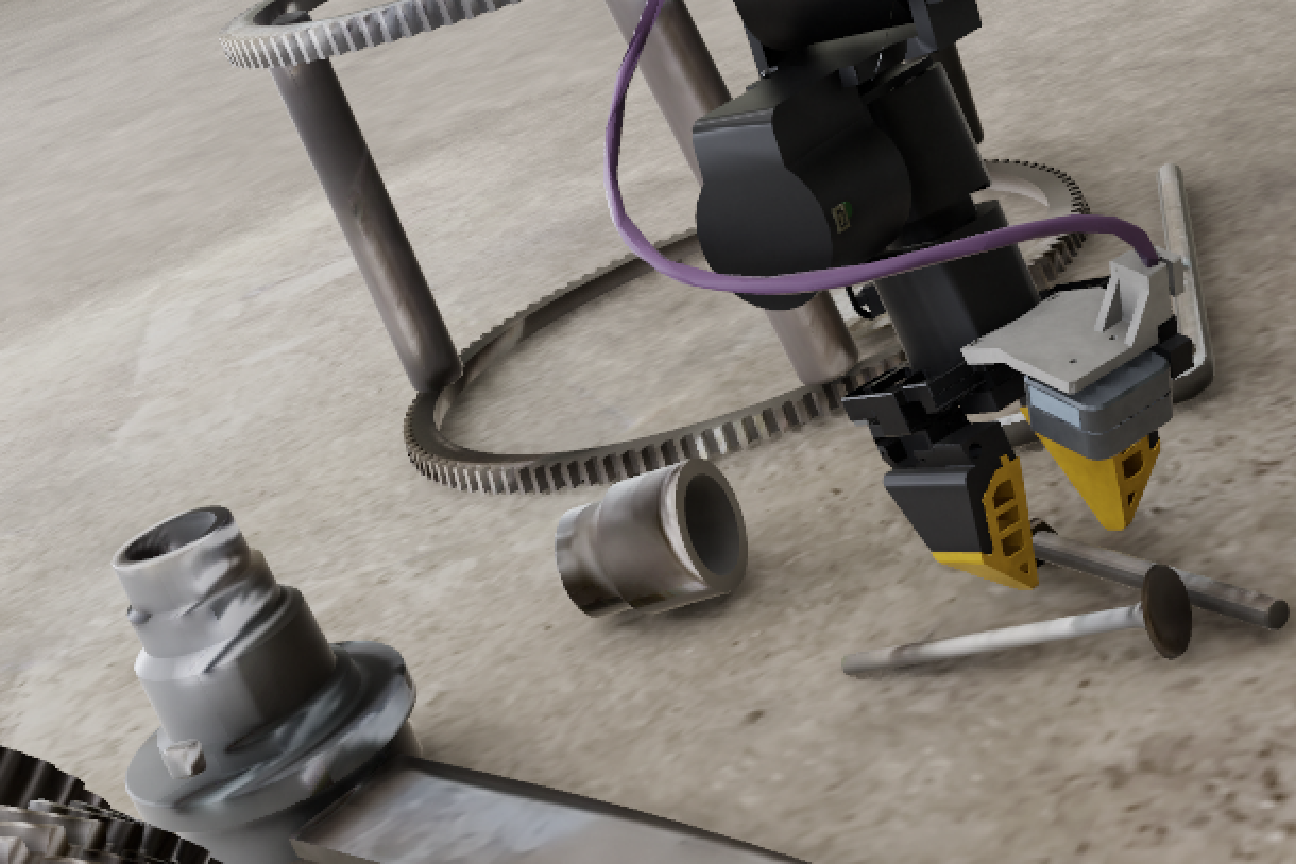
the silver large socket at (632,561) end-to-end length (meters) = 0.09
the silver large socket at (632,561) width (real) (meters) = 0.06
shallower of the engine valve at (1161,612) and the silver large socket at (632,561) = engine valve
the steel bearing hub at (262,735) distance to camera (meters) = 0.99
